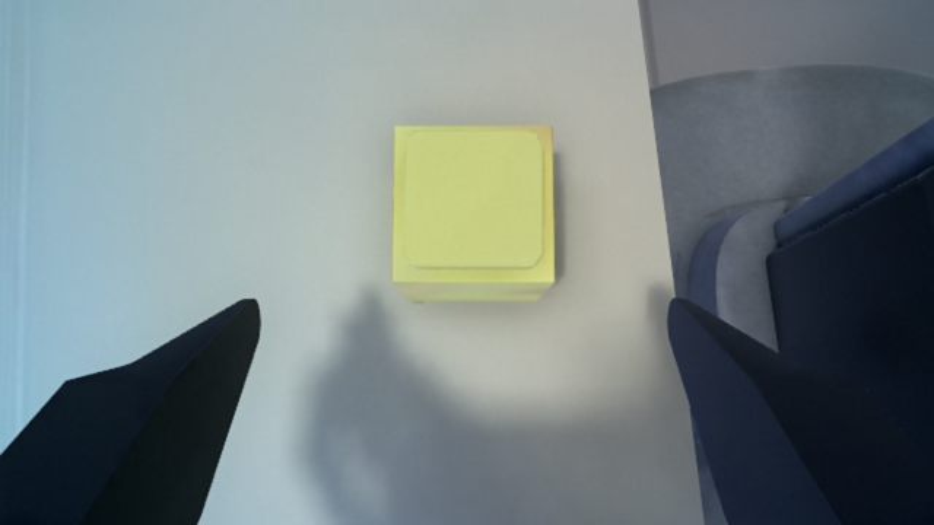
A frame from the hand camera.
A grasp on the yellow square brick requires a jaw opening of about 3.1 cm.
